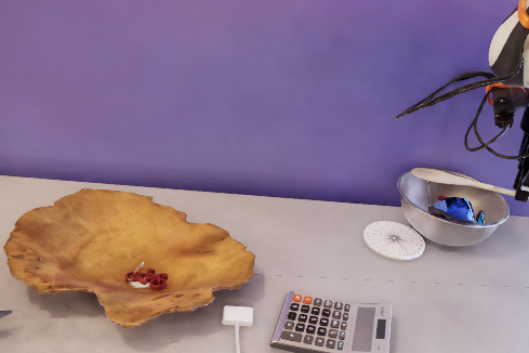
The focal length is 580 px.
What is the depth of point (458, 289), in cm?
89.1
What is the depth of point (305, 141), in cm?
102.4
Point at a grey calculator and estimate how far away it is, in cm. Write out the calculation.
Position in the image: (309, 326)
Edges: (277, 321), (389, 336)
Size in the image = sqrt((389 - 277)^2 + (336 - 321)^2) = 113 px
True size: about 14.3 cm
Depth = focal length * true size / size in the image = 580 * 14.3 / 113 = 73.4 cm
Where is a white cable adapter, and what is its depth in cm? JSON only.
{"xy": [247, 318], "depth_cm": 74.1}
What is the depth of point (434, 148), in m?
1.080
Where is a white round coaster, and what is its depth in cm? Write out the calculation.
Position in the image: (397, 246)
Edges: (364, 230), (424, 250)
Size in the image = sqrt((424 - 364)^2 + (250 - 230)^2) = 63 px
True size: about 10.4 cm
Depth = focal length * true size / size in the image = 580 * 10.4 / 63 = 95.7 cm
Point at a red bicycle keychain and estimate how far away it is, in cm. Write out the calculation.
Position in the image: (141, 282)
Edges: (132, 271), (165, 287)
Size in the image = sqrt((165 - 132)^2 + (287 - 271)^2) = 37 px
True size: about 4.9 cm
Depth = focal length * true size / size in the image = 580 * 4.9 / 37 = 76.8 cm
